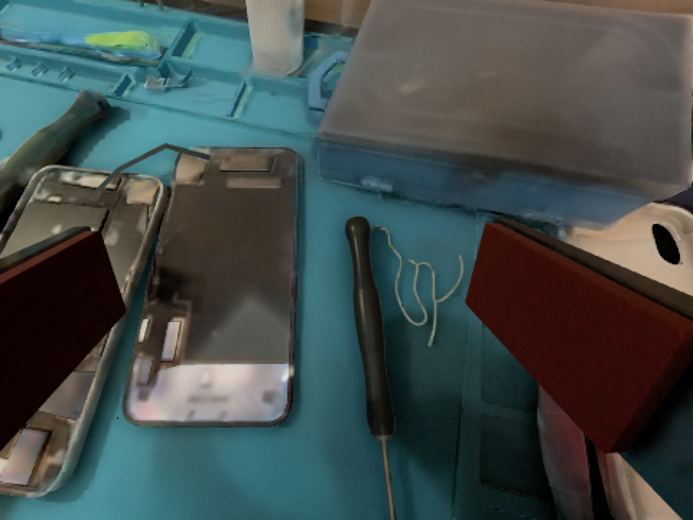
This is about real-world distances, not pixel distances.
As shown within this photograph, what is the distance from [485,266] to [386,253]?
0.304 ft

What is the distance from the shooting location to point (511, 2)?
7.26 inches

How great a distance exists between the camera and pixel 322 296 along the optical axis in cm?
15.5

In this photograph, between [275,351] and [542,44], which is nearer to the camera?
[275,351]

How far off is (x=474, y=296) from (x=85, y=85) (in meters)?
0.27

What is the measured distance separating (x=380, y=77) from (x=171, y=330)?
16.8 centimetres

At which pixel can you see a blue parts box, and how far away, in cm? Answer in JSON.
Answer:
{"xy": [461, 181], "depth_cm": 16.5}

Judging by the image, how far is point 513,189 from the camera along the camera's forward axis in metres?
0.17

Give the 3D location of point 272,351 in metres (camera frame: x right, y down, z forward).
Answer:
(-0.037, 0.044, 0.137)

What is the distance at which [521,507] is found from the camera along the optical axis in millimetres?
133

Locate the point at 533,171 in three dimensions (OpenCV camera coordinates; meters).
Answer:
(0.088, -0.043, 0.156)

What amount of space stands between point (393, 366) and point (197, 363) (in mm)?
94

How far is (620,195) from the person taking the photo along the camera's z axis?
16.6 cm

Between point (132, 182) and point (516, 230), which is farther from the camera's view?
point (132, 182)

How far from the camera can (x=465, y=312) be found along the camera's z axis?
0.534 feet

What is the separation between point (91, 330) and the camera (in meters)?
0.06

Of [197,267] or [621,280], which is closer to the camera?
[621,280]

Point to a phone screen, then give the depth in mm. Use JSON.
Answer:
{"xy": [238, 309], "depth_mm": 142}

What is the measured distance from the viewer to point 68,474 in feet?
0.35
